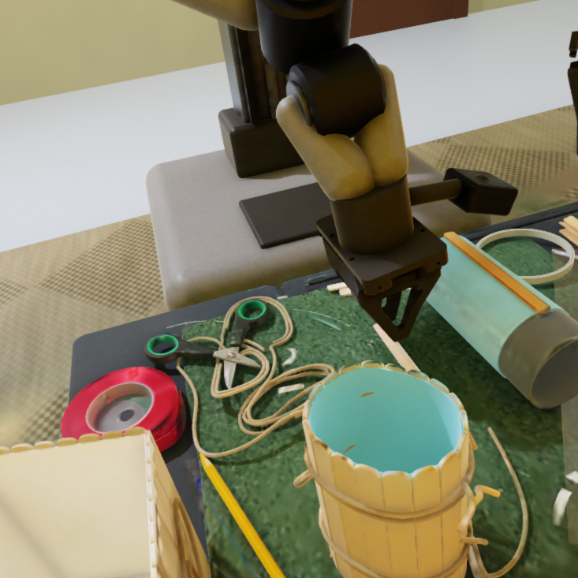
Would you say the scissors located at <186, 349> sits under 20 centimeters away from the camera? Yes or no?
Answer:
no
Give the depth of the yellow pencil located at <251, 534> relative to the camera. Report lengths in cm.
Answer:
roughly 33.1 centimeters
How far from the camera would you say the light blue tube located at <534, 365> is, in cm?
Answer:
roughly 35.7 centimeters
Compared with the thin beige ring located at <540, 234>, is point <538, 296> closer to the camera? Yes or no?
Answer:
yes
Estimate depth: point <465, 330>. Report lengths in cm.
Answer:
roughly 42.2 centimeters
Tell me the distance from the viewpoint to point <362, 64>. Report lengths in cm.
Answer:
roughly 33.7 centimeters
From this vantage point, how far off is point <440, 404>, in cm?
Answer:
roughly 25.0 centimeters
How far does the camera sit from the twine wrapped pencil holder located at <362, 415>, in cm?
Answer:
roughly 28.6 centimeters
